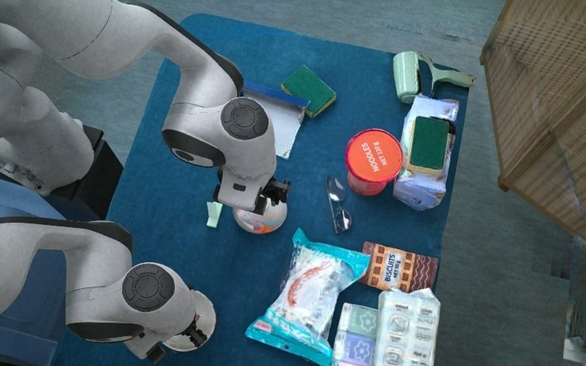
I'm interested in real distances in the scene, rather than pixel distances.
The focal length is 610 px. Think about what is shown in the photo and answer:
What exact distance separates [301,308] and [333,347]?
101 millimetres

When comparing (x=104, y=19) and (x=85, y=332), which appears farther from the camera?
(x=85, y=332)

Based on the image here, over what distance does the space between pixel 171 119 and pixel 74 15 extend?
0.843 feet

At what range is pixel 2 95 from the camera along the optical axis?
98.5 centimetres

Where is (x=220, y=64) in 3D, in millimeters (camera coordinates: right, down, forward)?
(-116, -189, 969)

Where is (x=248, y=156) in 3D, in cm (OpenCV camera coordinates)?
(-6.8, -4.0, 93.1)

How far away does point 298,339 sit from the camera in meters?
1.146

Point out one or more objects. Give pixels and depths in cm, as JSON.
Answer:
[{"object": "light green lint roller", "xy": [404, 67], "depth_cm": 137.4}]

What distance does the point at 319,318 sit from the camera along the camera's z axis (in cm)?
116.4

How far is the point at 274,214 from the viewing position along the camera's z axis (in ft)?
4.102

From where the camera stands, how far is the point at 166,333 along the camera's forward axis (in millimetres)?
962

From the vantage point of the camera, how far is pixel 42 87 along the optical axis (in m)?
2.276

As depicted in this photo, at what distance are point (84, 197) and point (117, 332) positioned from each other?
53.8cm

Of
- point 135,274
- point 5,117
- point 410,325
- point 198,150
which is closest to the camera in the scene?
point 135,274

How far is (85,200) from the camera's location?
1350mm

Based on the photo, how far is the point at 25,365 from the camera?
133.0 centimetres

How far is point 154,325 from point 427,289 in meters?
0.544

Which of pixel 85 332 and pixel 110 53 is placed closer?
pixel 110 53
